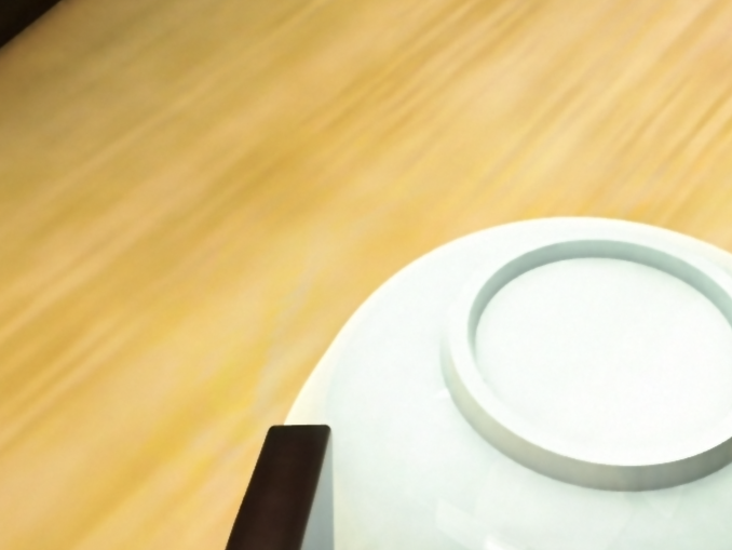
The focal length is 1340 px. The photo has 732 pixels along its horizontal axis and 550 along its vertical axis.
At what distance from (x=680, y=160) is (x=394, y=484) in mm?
174

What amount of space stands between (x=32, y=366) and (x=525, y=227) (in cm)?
12.1

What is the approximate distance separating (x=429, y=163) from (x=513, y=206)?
28mm

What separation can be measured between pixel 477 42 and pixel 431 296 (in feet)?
0.57

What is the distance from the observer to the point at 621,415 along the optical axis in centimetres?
21.7

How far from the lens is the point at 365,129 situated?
0.37 m

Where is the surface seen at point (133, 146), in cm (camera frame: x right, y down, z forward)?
(-6.3, -3.5, 36.5)

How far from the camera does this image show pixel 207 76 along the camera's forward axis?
15.27 inches

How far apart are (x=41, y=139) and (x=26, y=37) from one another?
51 millimetres

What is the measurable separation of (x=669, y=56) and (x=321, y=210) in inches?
4.80

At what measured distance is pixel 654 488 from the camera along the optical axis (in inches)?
8.17

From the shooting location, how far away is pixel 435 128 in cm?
36.9

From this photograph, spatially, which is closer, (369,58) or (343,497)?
(343,497)

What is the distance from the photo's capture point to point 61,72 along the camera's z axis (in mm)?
390

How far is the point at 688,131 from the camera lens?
367 millimetres

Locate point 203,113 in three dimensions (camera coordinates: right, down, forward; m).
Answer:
(-0.045, -0.045, 0.375)

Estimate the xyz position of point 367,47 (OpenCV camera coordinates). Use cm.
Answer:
(0.1, -6.8, 39.8)

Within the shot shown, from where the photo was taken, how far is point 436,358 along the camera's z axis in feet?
0.75

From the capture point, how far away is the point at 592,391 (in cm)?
22.0
